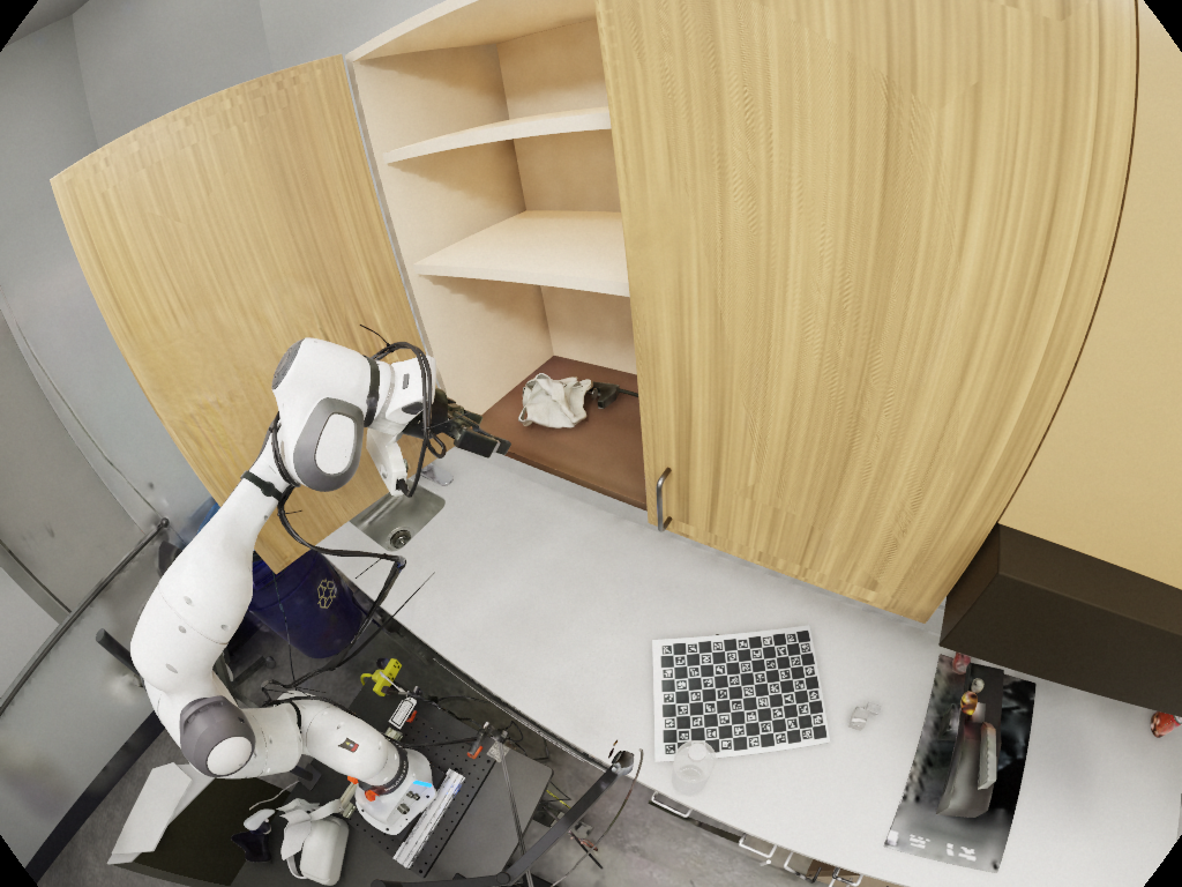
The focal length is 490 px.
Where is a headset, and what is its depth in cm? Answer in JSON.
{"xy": [322, 859], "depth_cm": 69.2}
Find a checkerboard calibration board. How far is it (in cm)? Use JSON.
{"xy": [748, 690], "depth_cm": 95.6}
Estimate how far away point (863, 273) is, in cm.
35.5
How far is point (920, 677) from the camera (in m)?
0.887
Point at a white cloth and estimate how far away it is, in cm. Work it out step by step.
Pixel: (560, 409)
Opposite edges: (523, 398), (582, 405)
Apparent span = √((582 − 523)² + (405 − 398)²) = 59 px
True span ≈ 11.8 cm
Depth = focal length × true span ÷ apparent span = 490 × 11.8 ÷ 59 = 98.0 cm
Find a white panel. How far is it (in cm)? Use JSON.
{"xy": [166, 777], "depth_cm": 87.6}
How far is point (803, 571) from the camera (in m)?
0.620
